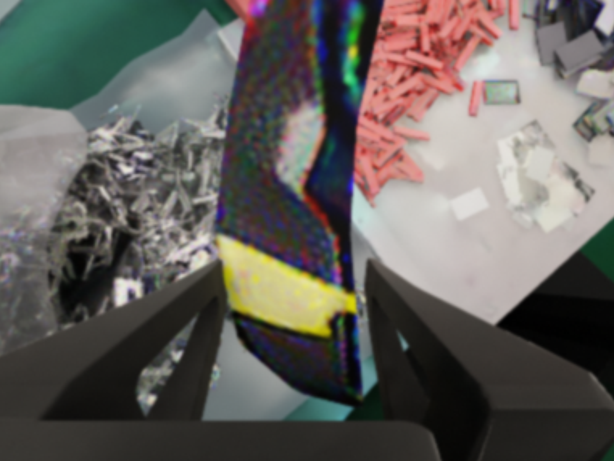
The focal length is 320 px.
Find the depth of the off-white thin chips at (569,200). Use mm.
251 millimetres
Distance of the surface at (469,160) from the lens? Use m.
0.254 metres
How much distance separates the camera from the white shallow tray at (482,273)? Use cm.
24.4 centimetres
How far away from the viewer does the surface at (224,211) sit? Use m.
0.111 metres
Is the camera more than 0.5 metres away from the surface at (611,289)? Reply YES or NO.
YES
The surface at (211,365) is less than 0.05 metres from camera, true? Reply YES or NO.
NO
